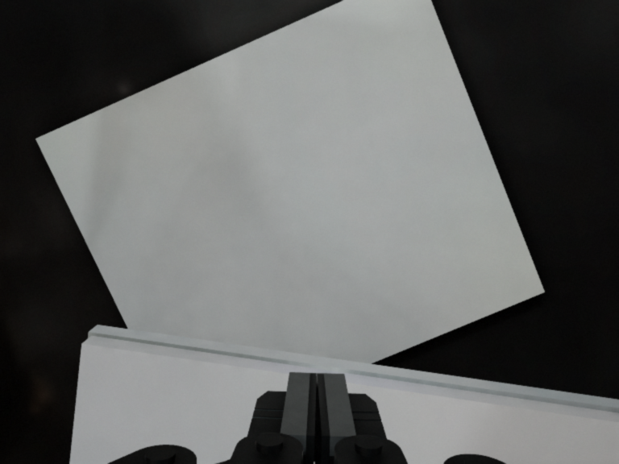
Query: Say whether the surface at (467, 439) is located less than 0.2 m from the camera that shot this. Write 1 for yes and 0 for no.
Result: 0
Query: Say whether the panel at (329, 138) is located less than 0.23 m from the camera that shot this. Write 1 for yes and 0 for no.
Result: 0
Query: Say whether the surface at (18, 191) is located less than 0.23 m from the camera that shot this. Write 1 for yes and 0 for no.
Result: 0
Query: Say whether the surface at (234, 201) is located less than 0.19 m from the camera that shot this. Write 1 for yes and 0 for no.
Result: 0
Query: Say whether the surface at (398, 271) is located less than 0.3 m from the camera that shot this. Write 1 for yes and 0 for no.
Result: 0
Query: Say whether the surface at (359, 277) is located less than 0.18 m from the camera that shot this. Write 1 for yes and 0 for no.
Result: 0
